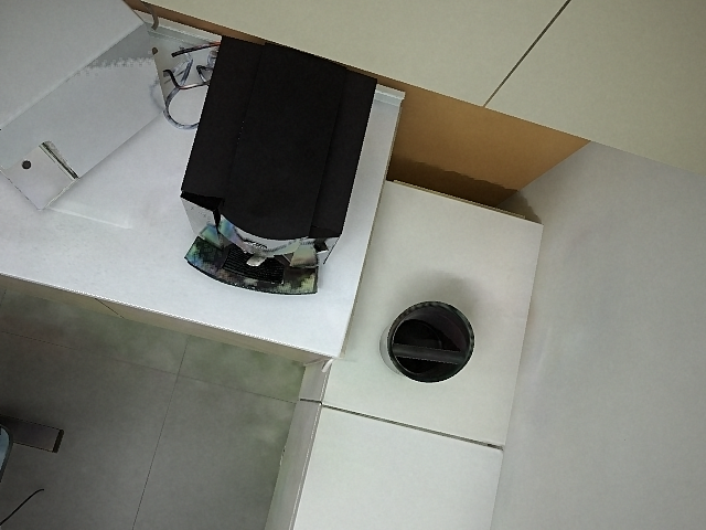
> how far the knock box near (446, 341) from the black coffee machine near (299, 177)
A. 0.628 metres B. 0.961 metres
A. 0.628 metres
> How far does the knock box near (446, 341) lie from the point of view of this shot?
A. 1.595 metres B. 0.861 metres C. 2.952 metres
A. 1.595 metres
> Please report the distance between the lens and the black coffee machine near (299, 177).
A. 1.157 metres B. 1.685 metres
A. 1.157 metres
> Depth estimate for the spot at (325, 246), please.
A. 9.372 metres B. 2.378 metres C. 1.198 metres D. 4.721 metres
C. 1.198 metres
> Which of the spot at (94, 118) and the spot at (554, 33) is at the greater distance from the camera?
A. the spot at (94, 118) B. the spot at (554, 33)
A. the spot at (94, 118)
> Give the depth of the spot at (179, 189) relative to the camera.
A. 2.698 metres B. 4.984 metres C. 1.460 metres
C. 1.460 metres
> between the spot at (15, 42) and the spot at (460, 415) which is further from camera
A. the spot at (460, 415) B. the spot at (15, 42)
A. the spot at (460, 415)
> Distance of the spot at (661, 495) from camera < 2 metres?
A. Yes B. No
A. Yes
